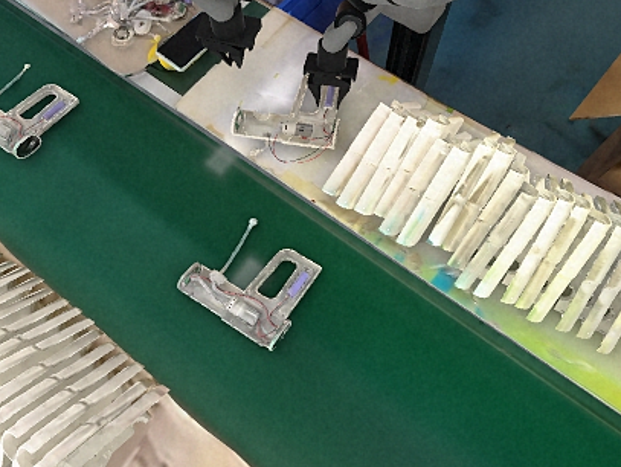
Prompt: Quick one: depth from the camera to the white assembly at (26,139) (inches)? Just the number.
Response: 42.7

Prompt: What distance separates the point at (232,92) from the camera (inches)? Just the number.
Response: 44.8

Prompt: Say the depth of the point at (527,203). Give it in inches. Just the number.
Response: 34.1

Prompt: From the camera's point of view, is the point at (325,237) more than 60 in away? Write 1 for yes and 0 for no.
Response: 0

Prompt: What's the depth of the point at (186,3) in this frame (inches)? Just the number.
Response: 47.5

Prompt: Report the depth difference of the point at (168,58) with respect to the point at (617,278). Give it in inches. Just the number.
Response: 10.3

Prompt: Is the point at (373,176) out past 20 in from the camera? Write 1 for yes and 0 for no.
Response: 1

